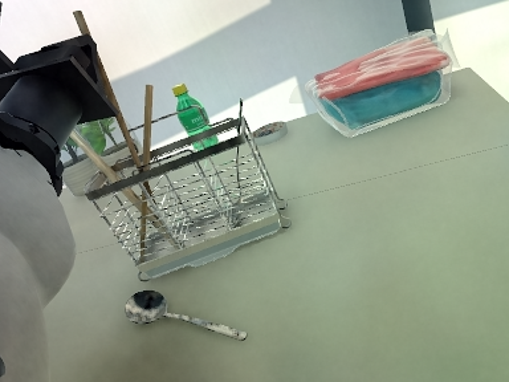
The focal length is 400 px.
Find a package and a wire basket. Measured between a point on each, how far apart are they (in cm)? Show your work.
Package: pixel (393, 82), depth: about 68.6 cm
Wire basket: pixel (158, 263), depth: about 51.7 cm
Offset across the image: about 43.9 cm
Depth offset = 68.6 - 51.7 = 16.9 cm
Total distance = sqrt(offset across the image^2 + depth offset^2) = sqrt(43.9^2 + 16.9^2) = 47.0 cm
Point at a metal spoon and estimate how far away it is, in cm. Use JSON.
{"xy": [146, 301], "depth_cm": 48.1}
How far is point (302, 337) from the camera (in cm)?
36.6
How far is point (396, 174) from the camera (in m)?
0.568
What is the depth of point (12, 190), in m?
0.224
